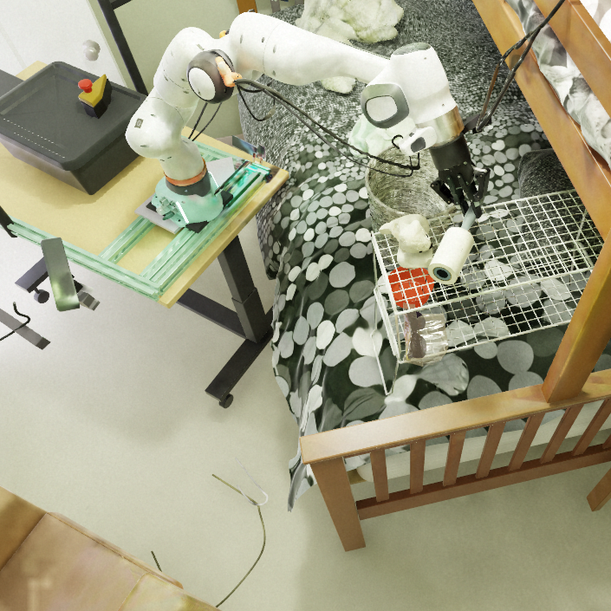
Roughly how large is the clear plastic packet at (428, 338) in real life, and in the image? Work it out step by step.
Physical size ≈ 10.0 cm
Edges: (404, 338), (447, 338)
Size in pixels = 447 − 404 = 43 px
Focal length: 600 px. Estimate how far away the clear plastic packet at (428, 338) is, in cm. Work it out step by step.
Distance from the camera = focal length × physical size ÷ size in pixels = 600 × 10.0 ÷ 43 = 139.5 cm
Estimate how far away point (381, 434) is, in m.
1.336
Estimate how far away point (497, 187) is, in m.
1.956
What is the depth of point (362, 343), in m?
1.647
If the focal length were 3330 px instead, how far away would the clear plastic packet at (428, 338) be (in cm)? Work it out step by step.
Distance from the camera = focal length × physical size ÷ size in pixels = 3330 × 10.0 ÷ 43 = 774.4 cm
